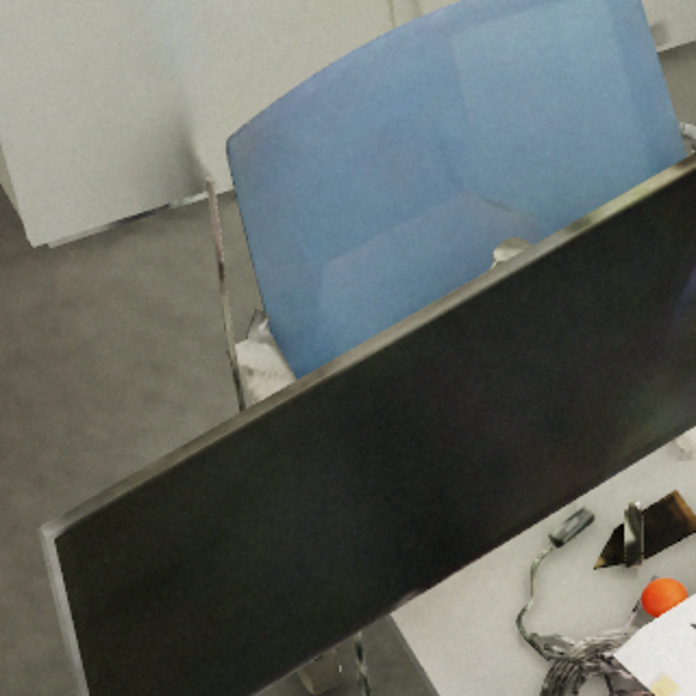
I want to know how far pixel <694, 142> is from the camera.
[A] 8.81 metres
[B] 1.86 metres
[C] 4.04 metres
C
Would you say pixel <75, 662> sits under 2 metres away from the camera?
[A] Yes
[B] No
B
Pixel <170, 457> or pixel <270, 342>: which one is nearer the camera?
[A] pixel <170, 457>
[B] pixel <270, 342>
A
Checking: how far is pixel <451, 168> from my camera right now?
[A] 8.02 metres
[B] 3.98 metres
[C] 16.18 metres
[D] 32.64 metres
B
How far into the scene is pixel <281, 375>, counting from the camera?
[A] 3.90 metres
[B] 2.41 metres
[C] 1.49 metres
A
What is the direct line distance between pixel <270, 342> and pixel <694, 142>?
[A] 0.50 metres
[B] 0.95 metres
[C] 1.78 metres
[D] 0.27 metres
A
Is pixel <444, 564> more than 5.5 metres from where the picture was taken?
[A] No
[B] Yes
A
